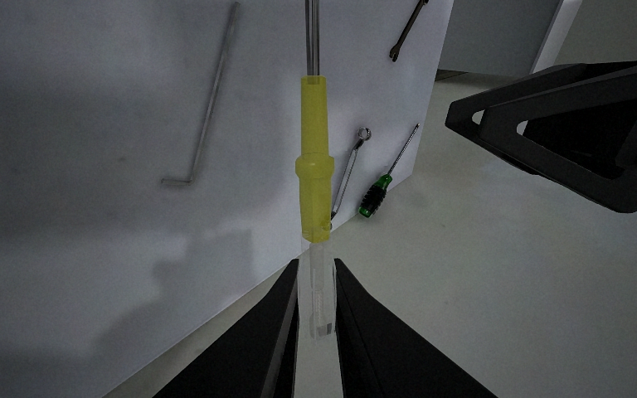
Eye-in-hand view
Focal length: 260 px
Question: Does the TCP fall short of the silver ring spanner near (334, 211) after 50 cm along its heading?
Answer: no

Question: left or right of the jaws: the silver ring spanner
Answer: right

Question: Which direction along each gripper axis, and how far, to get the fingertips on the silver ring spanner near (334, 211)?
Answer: 3.8 cm to the right / 15.5 cm down / 31.8 cm forward

